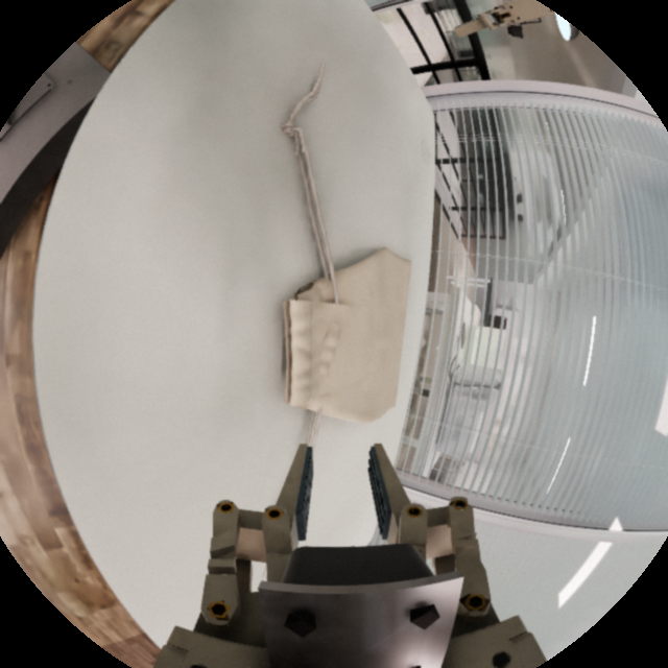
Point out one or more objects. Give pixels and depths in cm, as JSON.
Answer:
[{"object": "beige cloth drawstring bag", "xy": [340, 357], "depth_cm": 26.6}]

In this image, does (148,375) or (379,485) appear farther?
(148,375)

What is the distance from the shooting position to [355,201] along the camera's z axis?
28.5 cm

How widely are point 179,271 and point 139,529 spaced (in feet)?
0.618

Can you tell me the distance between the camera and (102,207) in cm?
9.4

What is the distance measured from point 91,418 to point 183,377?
0.068m

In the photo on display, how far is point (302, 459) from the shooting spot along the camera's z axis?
12.5 centimetres

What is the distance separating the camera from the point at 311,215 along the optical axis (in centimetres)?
22.2

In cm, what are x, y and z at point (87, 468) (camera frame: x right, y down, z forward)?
(-14.7, 8.0, 9.8)

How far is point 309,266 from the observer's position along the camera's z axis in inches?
9.50

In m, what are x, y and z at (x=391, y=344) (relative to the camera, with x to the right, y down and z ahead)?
(0.090, 0.017, 0.411)

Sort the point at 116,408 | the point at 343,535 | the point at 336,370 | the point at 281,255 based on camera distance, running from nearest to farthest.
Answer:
the point at 116,408, the point at 281,255, the point at 336,370, the point at 343,535

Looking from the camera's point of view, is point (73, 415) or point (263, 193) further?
point (263, 193)

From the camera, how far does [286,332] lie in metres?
0.212

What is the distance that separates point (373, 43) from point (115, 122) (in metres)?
0.443

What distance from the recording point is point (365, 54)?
0.806 ft

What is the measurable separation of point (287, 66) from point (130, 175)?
185mm

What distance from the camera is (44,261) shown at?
7.3 centimetres
